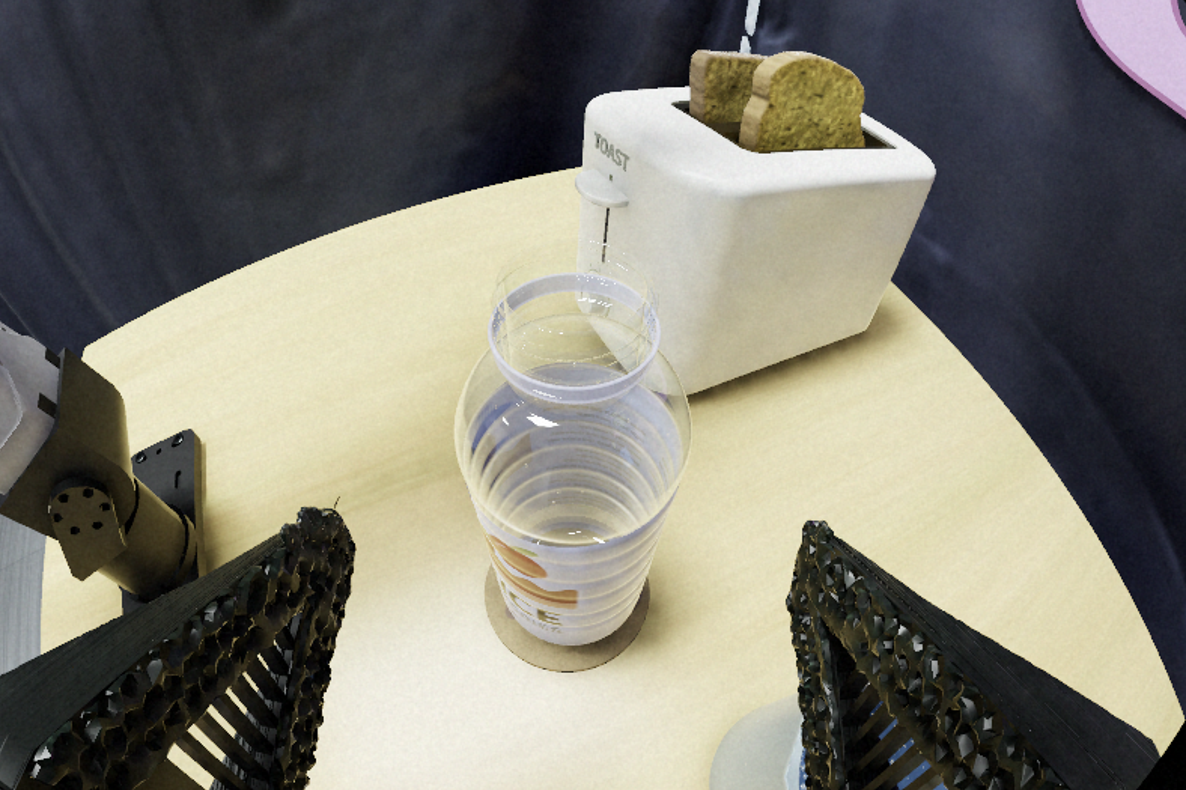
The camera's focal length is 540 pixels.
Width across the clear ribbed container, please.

I'd estimate 6.7 cm.

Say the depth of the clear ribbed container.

I'd say 13.4 cm.

